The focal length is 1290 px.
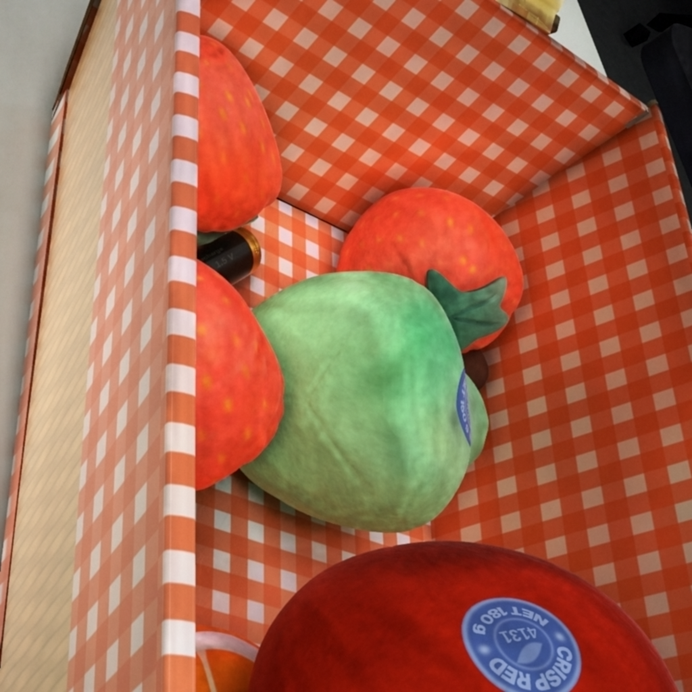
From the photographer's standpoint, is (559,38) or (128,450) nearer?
(128,450)

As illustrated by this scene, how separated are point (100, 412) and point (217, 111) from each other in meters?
0.103

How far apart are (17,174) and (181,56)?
0.360 feet

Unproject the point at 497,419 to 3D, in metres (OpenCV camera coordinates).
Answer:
(0.044, 0.022, 0.375)

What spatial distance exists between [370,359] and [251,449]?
3.5 cm

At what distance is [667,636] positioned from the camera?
317mm

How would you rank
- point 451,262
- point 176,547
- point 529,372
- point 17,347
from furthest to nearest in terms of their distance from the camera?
1. point 529,372
2. point 451,262
3. point 17,347
4. point 176,547

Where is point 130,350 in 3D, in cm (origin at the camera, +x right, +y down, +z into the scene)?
(-3.8, 0.1, 22.5)

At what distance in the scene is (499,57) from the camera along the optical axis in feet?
1.194

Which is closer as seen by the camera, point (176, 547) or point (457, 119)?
point (176, 547)

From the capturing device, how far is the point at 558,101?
0.380m

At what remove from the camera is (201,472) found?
0.937ft

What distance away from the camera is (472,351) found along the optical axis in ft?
1.244

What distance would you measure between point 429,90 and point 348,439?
0.390 ft

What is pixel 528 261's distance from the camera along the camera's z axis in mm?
394

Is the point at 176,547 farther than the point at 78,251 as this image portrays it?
No

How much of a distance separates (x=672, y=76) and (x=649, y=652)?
1.542ft

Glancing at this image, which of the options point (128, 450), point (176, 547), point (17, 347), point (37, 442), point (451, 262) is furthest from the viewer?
point (451, 262)

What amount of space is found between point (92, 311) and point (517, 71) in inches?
6.54

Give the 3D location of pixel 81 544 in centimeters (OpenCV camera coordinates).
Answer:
(-4.7, 3.5, 22.6)

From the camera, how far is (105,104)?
11.55 inches

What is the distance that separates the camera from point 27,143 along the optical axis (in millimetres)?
341

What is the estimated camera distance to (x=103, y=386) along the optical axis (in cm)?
23.6
